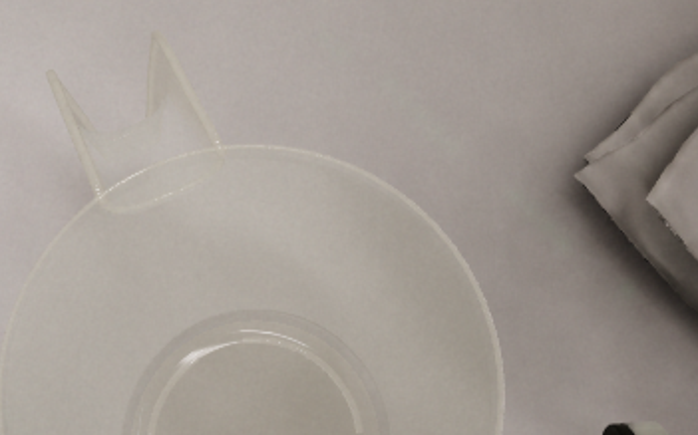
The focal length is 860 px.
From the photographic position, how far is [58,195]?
24.0 centimetres

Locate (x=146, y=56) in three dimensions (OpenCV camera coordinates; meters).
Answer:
(-0.062, -0.050, 0.260)

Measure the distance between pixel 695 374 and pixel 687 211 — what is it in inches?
1.92

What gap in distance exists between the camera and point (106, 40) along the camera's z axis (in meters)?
0.261

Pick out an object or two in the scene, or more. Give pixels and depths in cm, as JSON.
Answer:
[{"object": "clear jug", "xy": [305, 300], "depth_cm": 21.4}]

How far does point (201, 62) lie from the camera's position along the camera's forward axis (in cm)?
26.1

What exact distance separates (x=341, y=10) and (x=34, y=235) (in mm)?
117

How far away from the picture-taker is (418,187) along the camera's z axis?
0.824 feet

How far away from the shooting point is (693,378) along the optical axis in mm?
237

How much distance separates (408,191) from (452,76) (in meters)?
0.042

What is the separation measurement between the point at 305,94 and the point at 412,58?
0.117 ft

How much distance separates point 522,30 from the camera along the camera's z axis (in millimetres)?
275

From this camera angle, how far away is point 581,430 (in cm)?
22.9

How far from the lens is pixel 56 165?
244 mm

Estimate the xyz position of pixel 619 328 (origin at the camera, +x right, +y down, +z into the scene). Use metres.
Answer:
(0.072, 0.030, 0.240)
